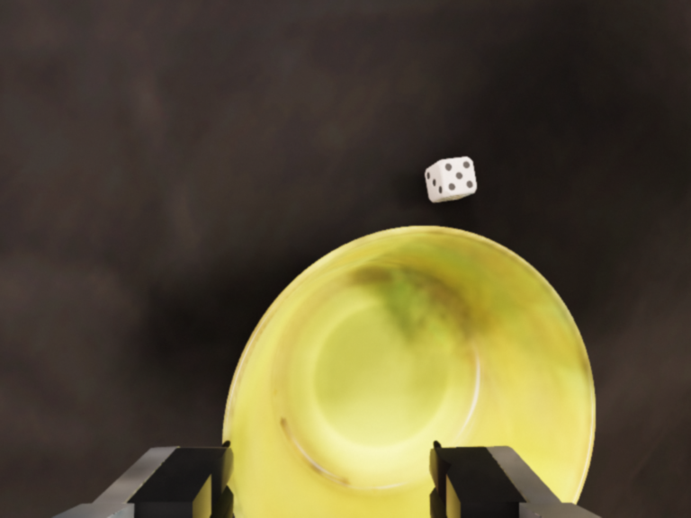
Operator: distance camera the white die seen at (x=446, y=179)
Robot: About 13.8 centimeters.
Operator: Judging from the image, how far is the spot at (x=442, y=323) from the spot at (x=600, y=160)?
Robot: About 12.3 centimeters.
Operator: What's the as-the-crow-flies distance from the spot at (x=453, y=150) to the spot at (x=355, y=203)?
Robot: About 5.5 centimeters.
